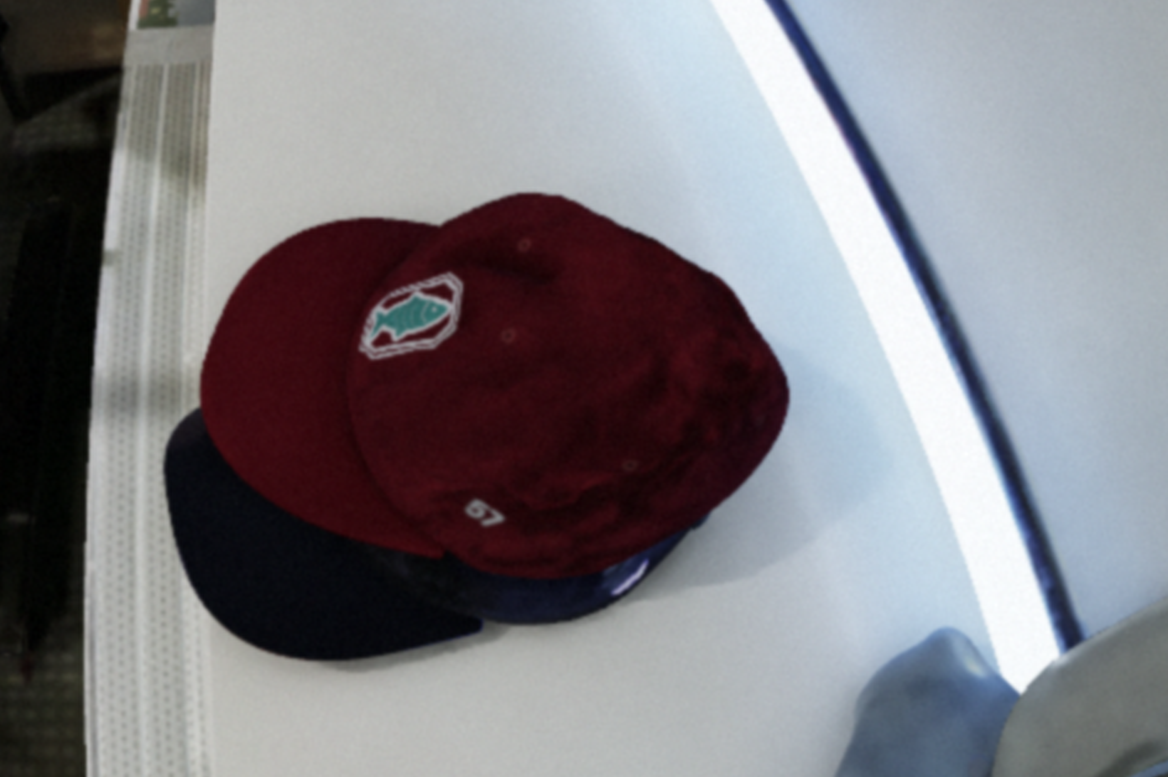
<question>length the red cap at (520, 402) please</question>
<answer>Around 28.1cm.</answer>
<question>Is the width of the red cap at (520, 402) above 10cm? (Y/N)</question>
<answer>Y.</answer>
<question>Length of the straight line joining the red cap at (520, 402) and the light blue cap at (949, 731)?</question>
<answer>Around 27.4cm.</answer>
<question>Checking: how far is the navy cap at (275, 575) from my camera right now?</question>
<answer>Around 43.7cm.</answer>
